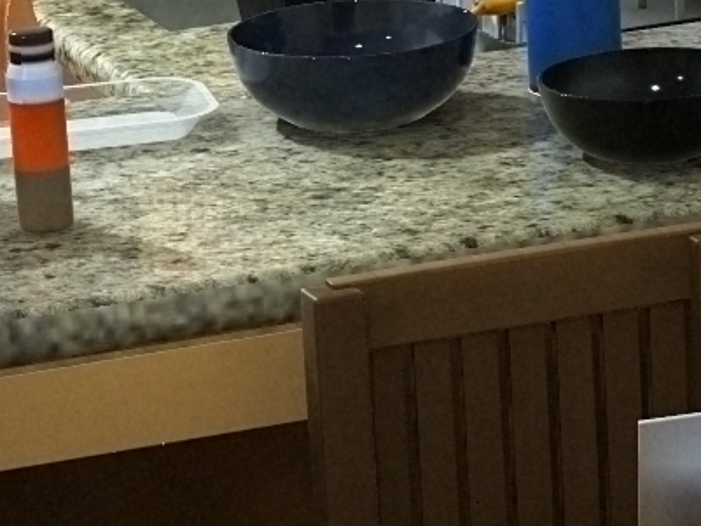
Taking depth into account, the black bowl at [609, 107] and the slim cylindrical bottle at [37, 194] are 0.40 m apart.
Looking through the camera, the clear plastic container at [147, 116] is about 3.42 m away.
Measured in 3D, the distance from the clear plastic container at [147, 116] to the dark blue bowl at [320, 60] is 0.19 m.
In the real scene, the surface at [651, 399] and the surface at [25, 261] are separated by 0.43 m, point to point.
